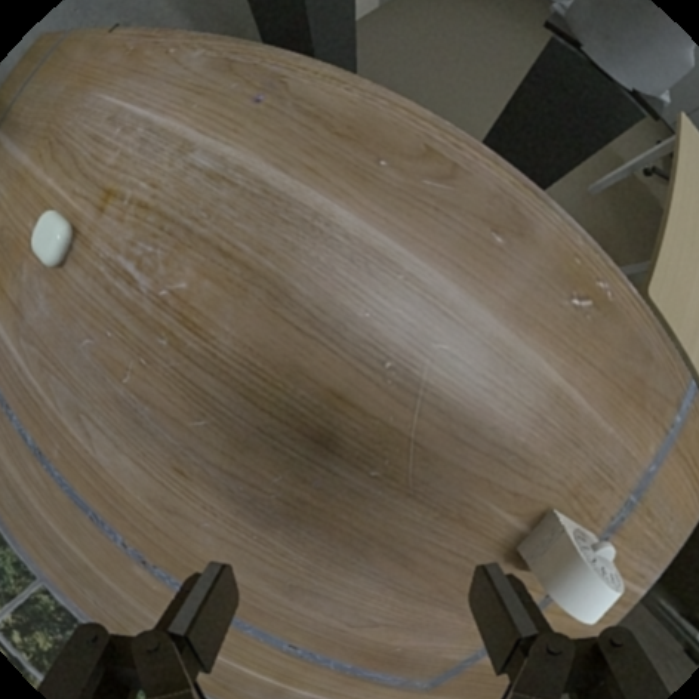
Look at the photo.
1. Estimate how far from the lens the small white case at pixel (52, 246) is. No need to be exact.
18 centimeters
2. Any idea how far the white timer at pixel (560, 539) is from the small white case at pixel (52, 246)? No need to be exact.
47 centimeters
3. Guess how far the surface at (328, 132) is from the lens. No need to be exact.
19 centimeters
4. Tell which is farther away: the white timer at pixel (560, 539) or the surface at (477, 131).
the surface at (477, 131)
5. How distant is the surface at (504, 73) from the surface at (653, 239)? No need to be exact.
108 centimeters
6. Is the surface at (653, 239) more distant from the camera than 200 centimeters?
no
